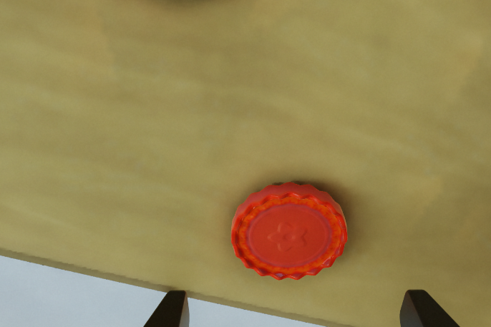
Q1. How much reach is still needed along the approach axis to get level with the red disc seen at [278, 249]?
A1. 2.3 centimetres

Q2. how far left-right is the red disc seen at [278, 249] relative to the hand
A2. left 0.3 centimetres

Q3. How far ahead of your fingertips is the spot at pixel [23, 202], counting only the way the gripper faces?
A3. 2.9 centimetres

Q4. Would the gripper have to move left or right to meet the spot at pixel [23, 202]?
A4. left

Q5. fingers to the spot at pixel [202, 164] how far
A5. 4.2 centimetres

